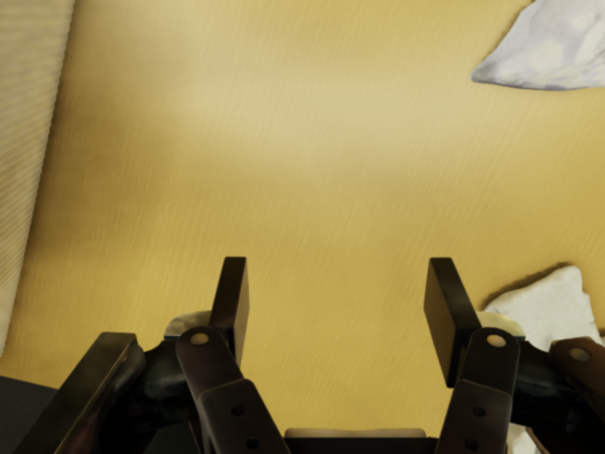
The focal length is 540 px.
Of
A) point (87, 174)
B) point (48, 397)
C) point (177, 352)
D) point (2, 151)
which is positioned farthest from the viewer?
point (48, 397)

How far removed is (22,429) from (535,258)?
1.43 metres

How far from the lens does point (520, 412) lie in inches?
5.32

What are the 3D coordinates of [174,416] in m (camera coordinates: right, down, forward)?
(-0.032, 0.048, 0.136)

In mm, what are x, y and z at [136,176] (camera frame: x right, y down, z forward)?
(-129, -40, 420)

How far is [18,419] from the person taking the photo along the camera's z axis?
4.601 feet

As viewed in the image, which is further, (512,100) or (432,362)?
(432,362)

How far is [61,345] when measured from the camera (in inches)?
18.65

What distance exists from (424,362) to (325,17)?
31.2 cm

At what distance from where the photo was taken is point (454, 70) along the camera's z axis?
15.74 inches

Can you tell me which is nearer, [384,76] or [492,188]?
[384,76]

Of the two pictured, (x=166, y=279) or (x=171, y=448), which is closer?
(x=166, y=279)

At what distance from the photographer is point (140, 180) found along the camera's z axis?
421 millimetres

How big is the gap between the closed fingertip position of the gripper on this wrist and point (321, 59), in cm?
25.0

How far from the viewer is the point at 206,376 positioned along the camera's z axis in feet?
0.41

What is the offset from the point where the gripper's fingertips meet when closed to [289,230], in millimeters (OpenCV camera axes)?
(-22, -13, 258)

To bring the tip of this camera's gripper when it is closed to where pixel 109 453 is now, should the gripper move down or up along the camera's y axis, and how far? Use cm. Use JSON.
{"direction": "down", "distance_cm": 3.9}

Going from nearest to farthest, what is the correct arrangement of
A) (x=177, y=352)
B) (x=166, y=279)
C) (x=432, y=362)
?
1. (x=177, y=352)
2. (x=166, y=279)
3. (x=432, y=362)

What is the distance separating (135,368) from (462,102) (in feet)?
1.15

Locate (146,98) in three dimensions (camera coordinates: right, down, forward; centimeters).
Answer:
(-11.5, -9.5, 39.8)

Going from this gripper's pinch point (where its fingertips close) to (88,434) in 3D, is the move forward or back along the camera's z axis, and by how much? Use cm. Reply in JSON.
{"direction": "back", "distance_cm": 7.4}

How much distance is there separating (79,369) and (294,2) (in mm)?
321

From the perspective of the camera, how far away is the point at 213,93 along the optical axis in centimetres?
39.9

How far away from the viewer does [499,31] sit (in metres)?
0.39

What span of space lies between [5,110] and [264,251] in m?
0.21

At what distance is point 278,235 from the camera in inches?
17.45

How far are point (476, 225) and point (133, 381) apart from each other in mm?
372
